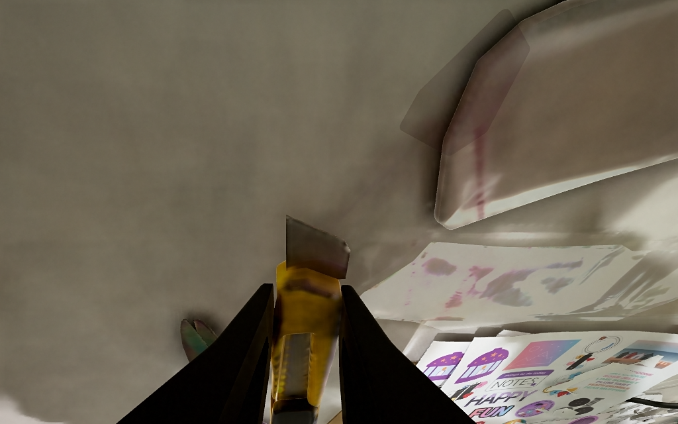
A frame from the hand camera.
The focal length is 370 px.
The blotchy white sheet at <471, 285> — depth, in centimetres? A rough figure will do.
18 centimetres

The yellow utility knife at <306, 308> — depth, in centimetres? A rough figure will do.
10 centimetres

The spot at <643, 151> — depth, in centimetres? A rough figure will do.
14 centimetres

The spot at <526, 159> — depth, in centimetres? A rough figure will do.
13 centimetres

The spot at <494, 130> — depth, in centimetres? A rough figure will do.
12 centimetres

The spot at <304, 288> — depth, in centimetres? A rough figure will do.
9 centimetres

